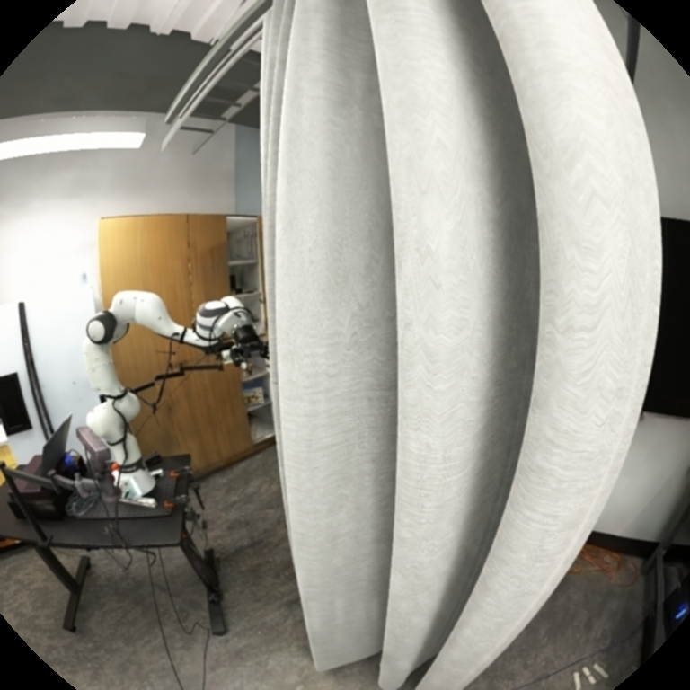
### Guess how far the closed wooden cabinet door near (204,230) is from the lens. [cm]
196.7 centimetres

### Guess how far the point at (308,41) is from the lens. [cm]
36.2 centimetres

### Guess how far the point at (244,597) is from the lens. [cm]
116.9 centimetres

### Guess how far the point at (333,120) is from the lens. [cm]
42.4 centimetres

### Guess how far the point at (214,532) is from the lens. [cm]
164.7 centimetres

### Guess how far the point at (417,181) is from the lens. [cm]
28.5 centimetres

### Please report the distance between the lens and the point at (490,62). [cm]
30.9 centimetres

### Tell me the distance from the viewpoint to the point at (367,119). [cm]
45.0 centimetres

